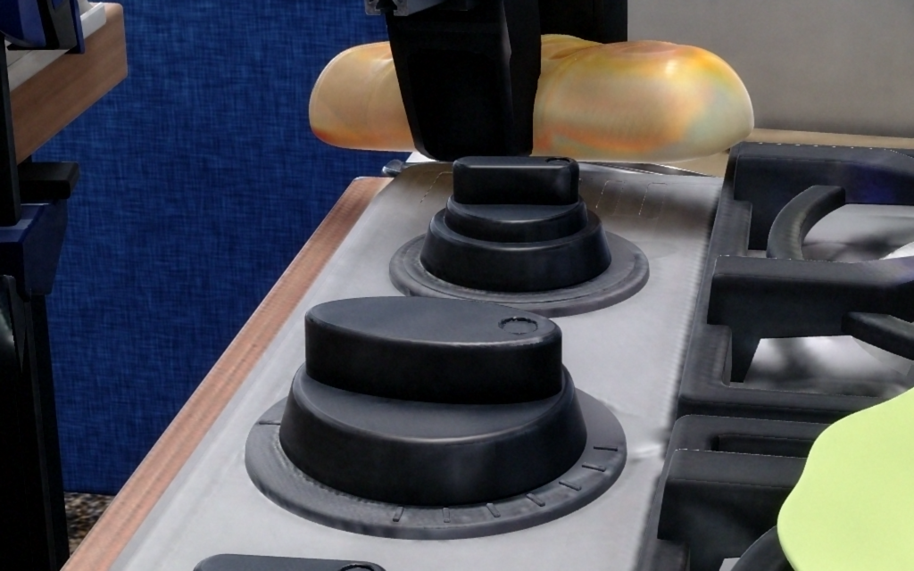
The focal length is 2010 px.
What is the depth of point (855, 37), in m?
0.769
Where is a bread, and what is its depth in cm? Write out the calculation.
Location: (661, 110)
Opposite edges: (535, 95), (753, 109)
Apparent size = sqrt((753 - 535)^2 + (109 - 95)^2) = 218 px
True size: about 4.4 cm
Depth = focal length * true size / apparent size = 2010 * 4.4 / 218 = 40.6 cm
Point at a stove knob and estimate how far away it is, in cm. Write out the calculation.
Location: (514, 218)
Opposite edges: (429, 224), (602, 224)
Apparent size = 602 - 429 = 173 px
True size: about 3.3 cm
Depth = focal length * true size / apparent size = 2010 * 3.3 / 173 = 38.3 cm
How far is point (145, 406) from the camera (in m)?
1.380
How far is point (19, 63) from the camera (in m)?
0.560
